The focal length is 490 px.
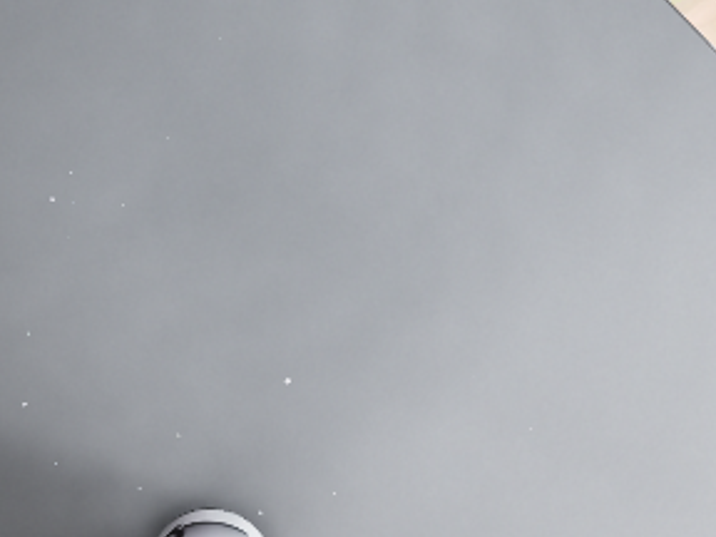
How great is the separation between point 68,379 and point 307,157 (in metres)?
0.132

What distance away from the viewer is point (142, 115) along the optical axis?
0.194 metres

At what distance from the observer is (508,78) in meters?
0.247

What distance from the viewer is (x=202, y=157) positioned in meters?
0.201

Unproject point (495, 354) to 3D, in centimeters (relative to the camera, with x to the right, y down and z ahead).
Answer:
(5.1, 4.1, 23.6)

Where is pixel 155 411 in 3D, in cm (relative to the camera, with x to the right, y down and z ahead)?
(-8.4, 5.9, 18.3)

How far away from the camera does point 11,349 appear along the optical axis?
16.5 centimetres

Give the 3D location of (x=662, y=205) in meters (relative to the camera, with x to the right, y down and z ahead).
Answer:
(0.110, -0.017, 0.266)

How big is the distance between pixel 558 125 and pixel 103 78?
181 mm

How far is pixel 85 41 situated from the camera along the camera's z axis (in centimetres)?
19.0

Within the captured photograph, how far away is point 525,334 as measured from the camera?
0.793 feet

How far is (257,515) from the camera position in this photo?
0.634 ft

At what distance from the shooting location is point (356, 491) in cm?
21.0

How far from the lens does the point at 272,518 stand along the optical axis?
0.196 m
